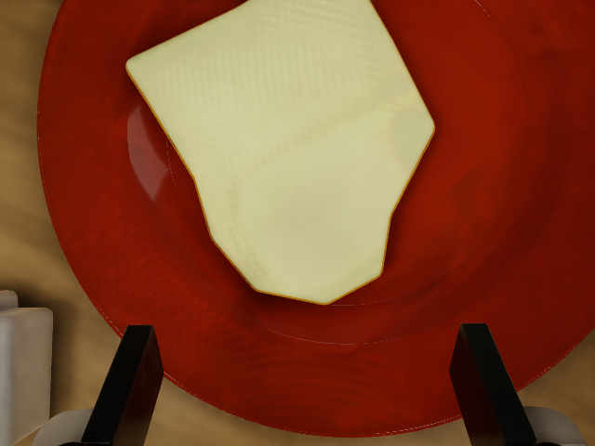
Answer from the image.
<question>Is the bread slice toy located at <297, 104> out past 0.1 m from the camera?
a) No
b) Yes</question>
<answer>b)</answer>
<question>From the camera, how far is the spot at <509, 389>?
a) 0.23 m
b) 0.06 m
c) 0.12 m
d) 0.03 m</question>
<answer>c)</answer>
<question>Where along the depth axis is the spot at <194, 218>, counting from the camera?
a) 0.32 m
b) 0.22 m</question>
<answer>b)</answer>
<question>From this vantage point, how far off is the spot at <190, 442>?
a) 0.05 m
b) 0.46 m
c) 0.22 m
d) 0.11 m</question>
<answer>c)</answer>
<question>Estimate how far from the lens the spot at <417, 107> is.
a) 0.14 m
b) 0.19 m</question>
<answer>b)</answer>
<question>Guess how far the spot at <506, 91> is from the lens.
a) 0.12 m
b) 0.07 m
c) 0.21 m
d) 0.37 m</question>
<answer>c)</answer>
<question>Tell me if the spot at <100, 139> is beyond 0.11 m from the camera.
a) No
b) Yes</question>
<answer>b)</answer>
